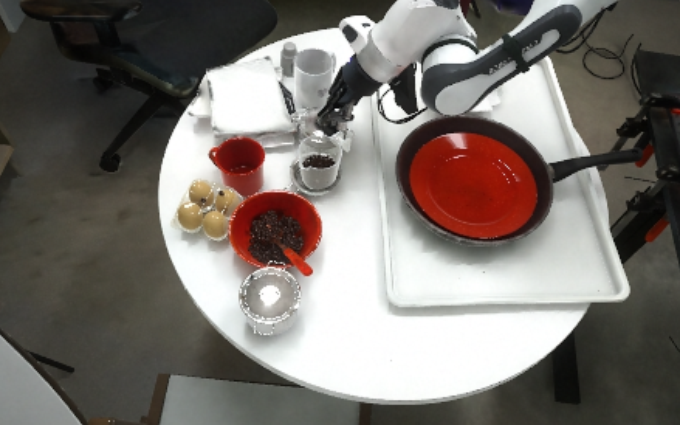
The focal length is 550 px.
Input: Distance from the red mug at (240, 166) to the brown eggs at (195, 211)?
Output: 177 millimeters
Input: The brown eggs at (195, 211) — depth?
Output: 967 millimeters
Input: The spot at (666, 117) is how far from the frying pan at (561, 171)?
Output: 295 millimeters
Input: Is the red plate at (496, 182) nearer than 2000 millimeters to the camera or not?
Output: Yes
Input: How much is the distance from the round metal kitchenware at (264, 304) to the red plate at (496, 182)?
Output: 542 millimeters
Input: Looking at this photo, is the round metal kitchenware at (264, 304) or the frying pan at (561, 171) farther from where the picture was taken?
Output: The frying pan
